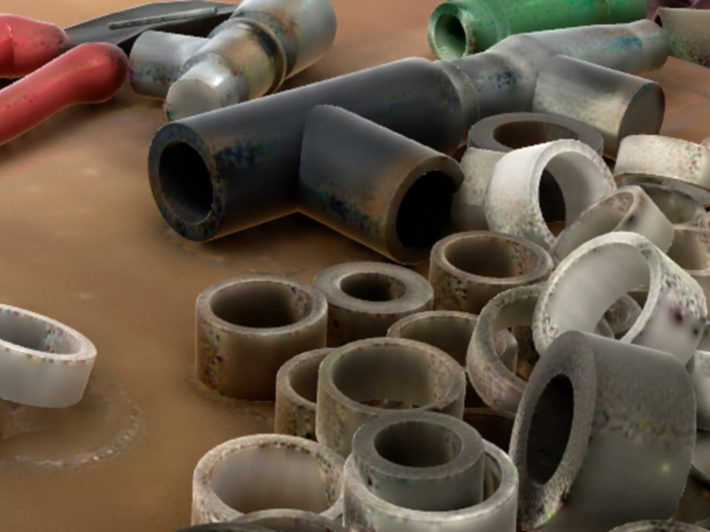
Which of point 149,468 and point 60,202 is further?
point 60,202

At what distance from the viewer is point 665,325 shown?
298mm

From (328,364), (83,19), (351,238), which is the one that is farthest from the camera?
(83,19)

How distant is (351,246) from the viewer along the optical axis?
1.307 feet

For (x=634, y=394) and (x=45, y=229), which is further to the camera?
(x=45, y=229)

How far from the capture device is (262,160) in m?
0.39

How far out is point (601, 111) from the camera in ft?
1.44

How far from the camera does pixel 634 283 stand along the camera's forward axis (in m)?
0.32

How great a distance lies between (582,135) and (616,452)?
0.535ft

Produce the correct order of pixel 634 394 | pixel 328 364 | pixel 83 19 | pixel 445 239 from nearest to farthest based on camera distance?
pixel 634 394, pixel 328 364, pixel 445 239, pixel 83 19

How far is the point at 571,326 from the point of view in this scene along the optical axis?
0.32 m

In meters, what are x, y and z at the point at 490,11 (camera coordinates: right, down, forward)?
(0.036, -0.068, 0.488)

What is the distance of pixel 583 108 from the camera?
44.1cm

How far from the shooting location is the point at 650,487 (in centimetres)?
27.3

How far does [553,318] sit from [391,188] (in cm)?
7.2

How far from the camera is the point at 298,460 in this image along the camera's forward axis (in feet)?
0.97

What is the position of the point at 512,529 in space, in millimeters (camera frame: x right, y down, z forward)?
(24, 40, 274)

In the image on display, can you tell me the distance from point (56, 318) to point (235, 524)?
4.74 inches

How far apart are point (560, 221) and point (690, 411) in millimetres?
144

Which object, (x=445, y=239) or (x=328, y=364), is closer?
(x=328, y=364)

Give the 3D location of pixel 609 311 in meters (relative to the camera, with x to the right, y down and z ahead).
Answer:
(0.050, 0.009, 0.356)

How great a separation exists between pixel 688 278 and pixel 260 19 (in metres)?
0.19

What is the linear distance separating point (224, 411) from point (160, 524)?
3.8 cm
